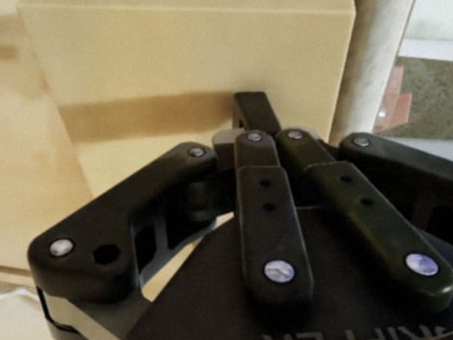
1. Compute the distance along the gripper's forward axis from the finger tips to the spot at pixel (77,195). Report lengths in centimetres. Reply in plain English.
The approach depth from the fingertips to the spot at pixel (77,195) is about 16.3 cm.
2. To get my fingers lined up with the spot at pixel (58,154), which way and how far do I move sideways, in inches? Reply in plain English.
To be in line with the spot at pixel (58,154), the fingertips should slide 5.0 in left.
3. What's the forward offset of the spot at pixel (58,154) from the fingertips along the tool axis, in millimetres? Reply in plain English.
Counting only the direction the gripper points, the spot at pixel (58,154) is ahead of the jaw tips by 149 mm.
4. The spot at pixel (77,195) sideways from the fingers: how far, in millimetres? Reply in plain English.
The left/right gap between the gripper fingers and the spot at pixel (77,195) measures 122 mm left.
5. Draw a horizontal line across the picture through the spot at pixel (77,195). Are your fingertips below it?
No.
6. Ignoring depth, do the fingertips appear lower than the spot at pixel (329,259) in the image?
No.
